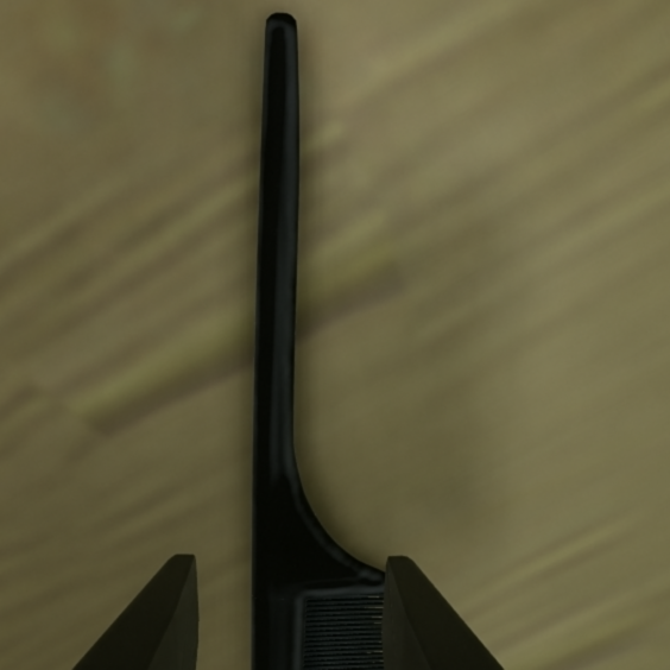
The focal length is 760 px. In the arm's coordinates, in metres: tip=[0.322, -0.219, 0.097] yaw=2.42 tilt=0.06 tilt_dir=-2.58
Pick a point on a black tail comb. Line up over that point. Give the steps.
Black tail comb: pixel (289, 613)
Where the gripper would land: (289, 475)
Error right in the picture ≈ 0.000 m
Error up in the picture ≈ -0.030 m
Picture right, in the arm's axes = (cos(yaw), sin(yaw)) = (cos(2.42), sin(2.42)) = (-0.751, 0.661)
Picture up, in the arm's axes = (-sin(yaw), cos(yaw)) = (-0.661, -0.751)
Move = error right · picture right + error up · picture up = 0.000 · (-0.751, 0.661) + (-0.030) · (-0.661, -0.751) = (0.020, 0.023) m
Target = tip + move = (0.322, -0.219) + (0.020, 0.023) = (0.342, -0.196) m
Distance to move = √(0.020² + 0.023²) = 0.030 m
Lined up to begin with (within 0.02 m)? 0.030 ≥ 0.02, so no
